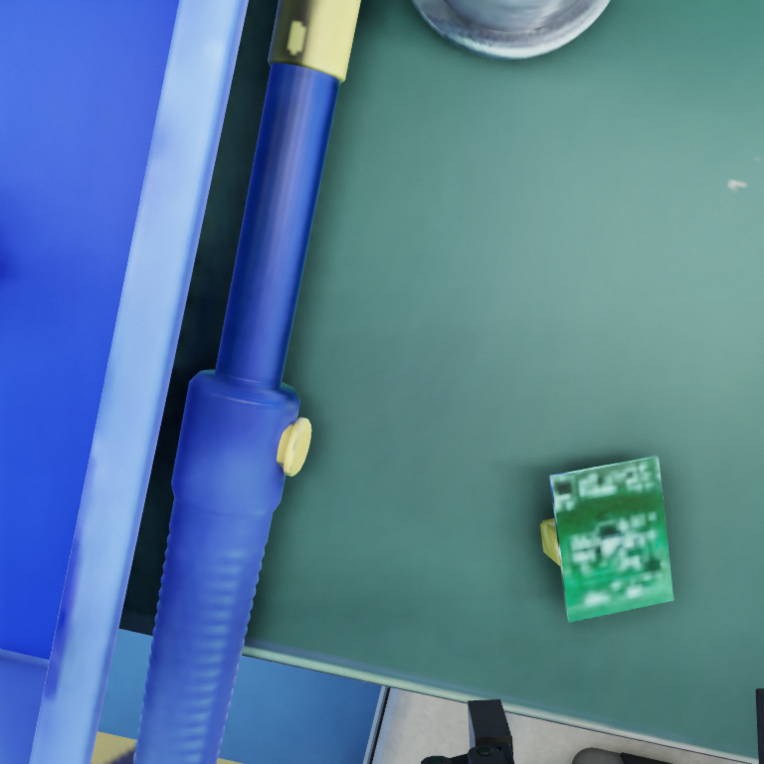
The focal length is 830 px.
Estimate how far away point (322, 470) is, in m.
0.279
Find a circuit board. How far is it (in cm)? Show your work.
Location: (612, 524)
Endpoints: (594, 466), (620, 611)
Apparent span = sqrt((620 - 594)^2 + (611 - 466)^2) = 147 px
Real span: about 4.8 cm
Depth = focal length * real span / apparent span = 830 * 4.8 / 147 = 27.1 cm
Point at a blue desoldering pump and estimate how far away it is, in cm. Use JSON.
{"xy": [198, 611], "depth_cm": 25.3}
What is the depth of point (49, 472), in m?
0.276
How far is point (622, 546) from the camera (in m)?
0.264
